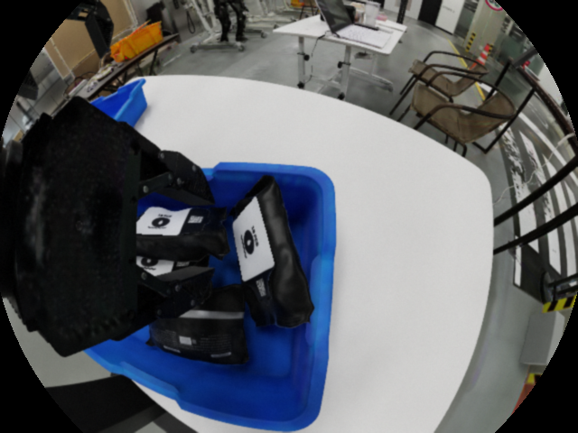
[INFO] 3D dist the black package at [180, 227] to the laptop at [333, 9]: 117.8 cm
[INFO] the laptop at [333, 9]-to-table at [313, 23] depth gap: 18.3 cm
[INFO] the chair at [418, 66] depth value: 110.8 cm
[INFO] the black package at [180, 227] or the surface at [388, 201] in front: The black package at [180, 227]
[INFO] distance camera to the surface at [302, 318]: 14.4 cm
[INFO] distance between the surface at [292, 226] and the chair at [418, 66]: 182.2 cm
